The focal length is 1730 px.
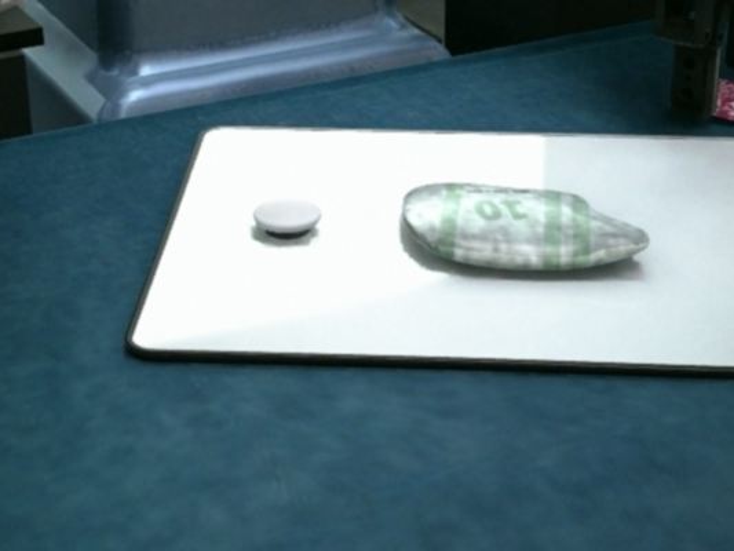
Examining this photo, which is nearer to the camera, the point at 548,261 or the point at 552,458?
the point at 552,458

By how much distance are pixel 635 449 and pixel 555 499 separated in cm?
4.3

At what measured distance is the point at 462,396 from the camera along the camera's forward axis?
0.633m

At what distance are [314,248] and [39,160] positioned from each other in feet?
0.564

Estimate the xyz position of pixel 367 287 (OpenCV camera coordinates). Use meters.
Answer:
(0.000, 0.005, 0.703)

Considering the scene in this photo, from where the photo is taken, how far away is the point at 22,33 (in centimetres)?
97.7

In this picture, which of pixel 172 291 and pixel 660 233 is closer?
pixel 172 291

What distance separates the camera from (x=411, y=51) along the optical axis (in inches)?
44.10

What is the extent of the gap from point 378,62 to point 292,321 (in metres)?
0.462

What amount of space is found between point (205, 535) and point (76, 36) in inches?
24.09

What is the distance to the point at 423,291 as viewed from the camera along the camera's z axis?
2.294 feet

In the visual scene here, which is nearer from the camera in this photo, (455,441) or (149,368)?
(455,441)

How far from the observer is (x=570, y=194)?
2.517 feet

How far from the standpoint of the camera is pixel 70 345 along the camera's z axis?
66.9cm

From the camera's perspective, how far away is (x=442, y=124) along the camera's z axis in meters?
0.869

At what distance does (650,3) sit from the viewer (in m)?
1.176

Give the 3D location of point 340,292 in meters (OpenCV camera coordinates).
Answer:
(-0.011, 0.007, 0.699)
